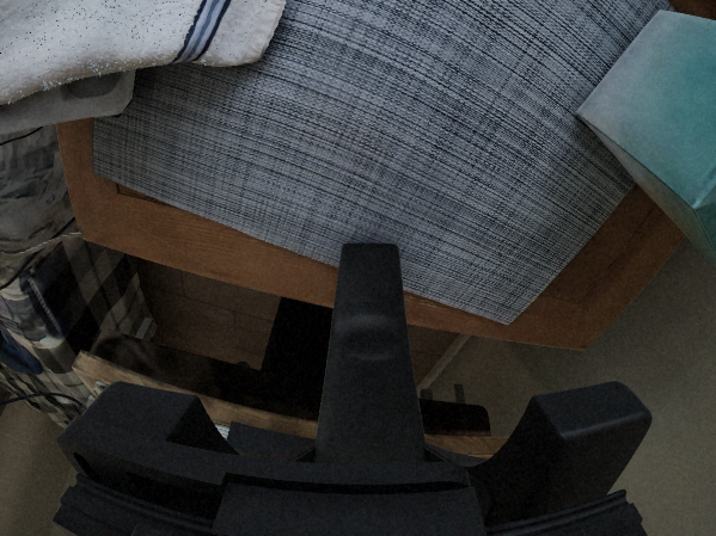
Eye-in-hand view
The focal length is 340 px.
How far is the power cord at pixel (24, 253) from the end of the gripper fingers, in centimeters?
33 cm
